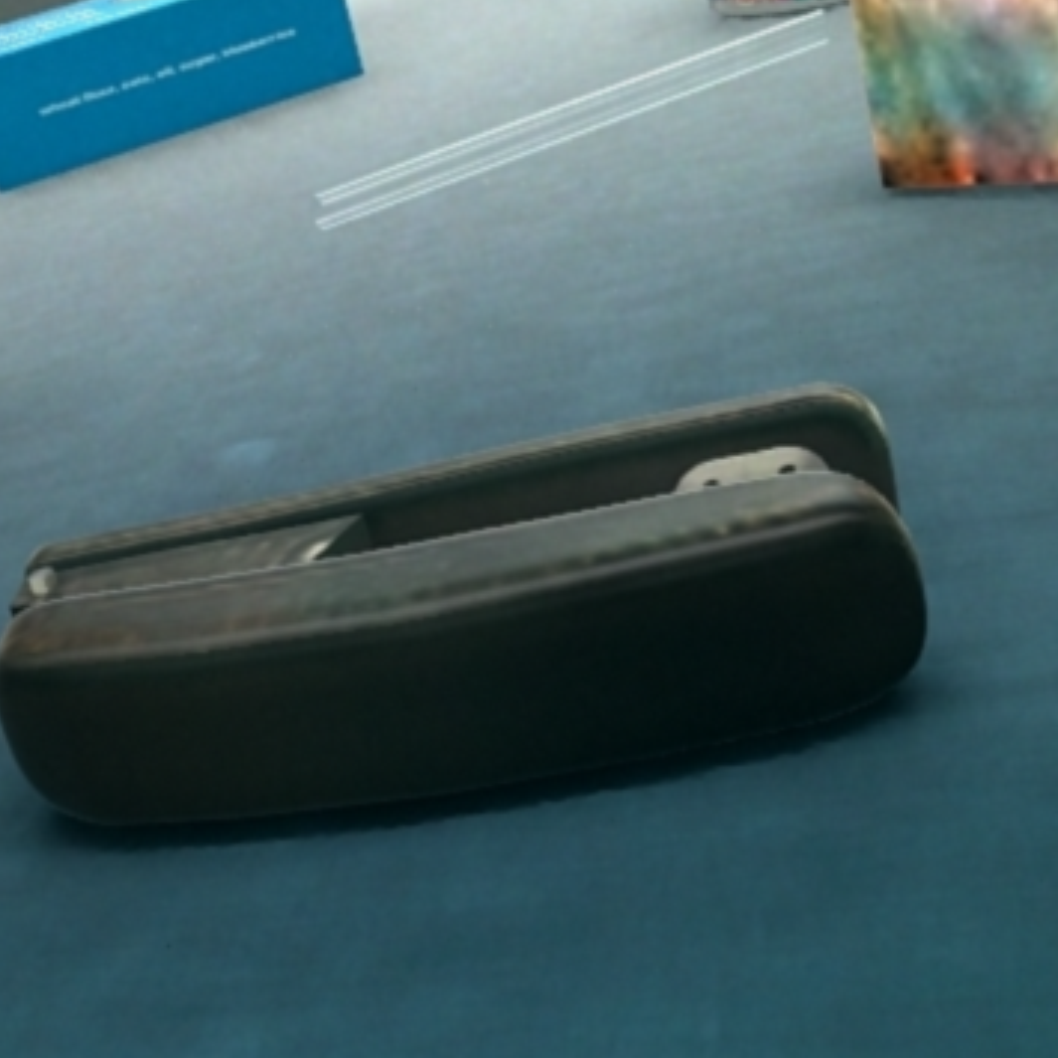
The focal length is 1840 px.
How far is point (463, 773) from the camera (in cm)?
22.3
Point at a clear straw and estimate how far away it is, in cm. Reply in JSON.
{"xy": [353, 207], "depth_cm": 52.3}
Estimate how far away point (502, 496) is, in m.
0.248
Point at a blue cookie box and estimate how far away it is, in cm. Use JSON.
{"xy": [171, 67], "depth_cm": 73.7}
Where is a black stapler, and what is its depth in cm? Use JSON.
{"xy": [743, 520], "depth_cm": 21.2}
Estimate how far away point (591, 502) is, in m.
0.247
